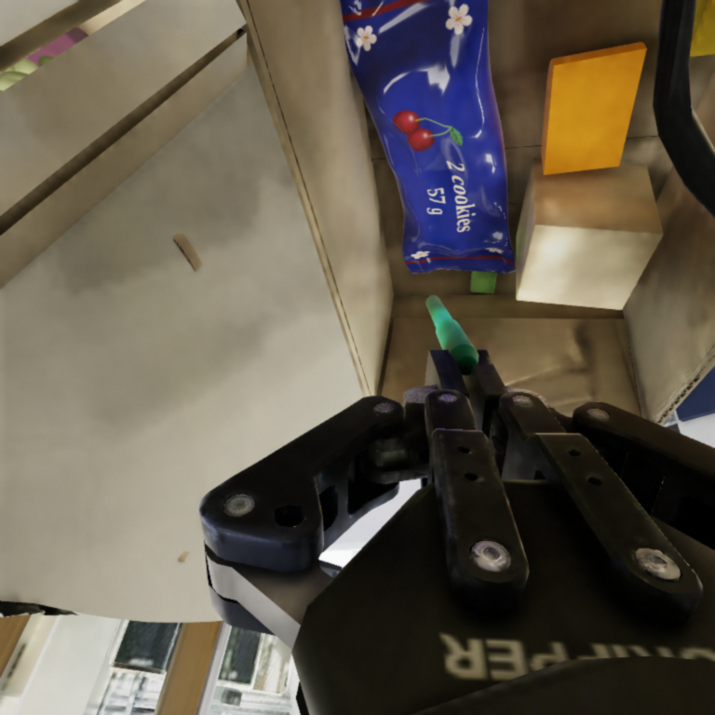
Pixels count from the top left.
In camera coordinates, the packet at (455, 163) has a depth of 8.2 in.
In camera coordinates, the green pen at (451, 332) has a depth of 6.9 in.
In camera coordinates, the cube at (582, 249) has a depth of 8.2 in.
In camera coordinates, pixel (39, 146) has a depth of 2.9 in.
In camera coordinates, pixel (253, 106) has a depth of 4.6 in.
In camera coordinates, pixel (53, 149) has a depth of 3.0 in.
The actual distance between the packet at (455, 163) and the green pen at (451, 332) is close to 3.5 in.
